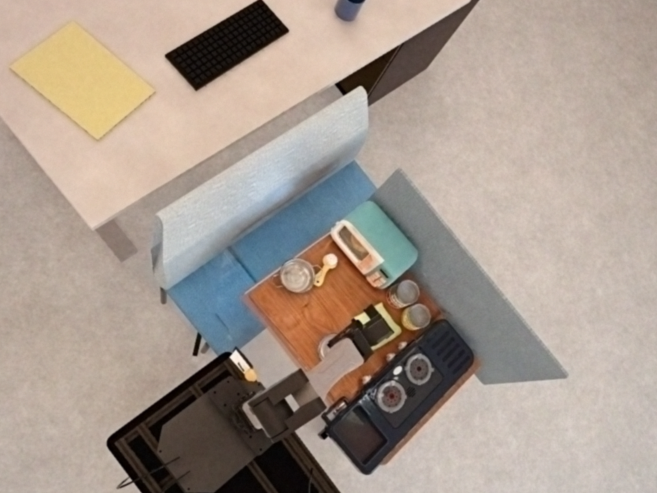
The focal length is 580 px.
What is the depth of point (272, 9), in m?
1.801
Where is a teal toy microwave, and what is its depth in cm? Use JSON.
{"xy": [387, 250], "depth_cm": 154.3}
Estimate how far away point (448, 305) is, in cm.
168.3
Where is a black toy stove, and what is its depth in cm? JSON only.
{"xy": [382, 420], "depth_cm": 153.6}
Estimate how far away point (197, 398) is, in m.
1.425
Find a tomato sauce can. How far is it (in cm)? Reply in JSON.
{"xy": [403, 291], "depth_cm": 161.5}
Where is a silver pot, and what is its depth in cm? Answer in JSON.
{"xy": [299, 281], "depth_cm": 159.5}
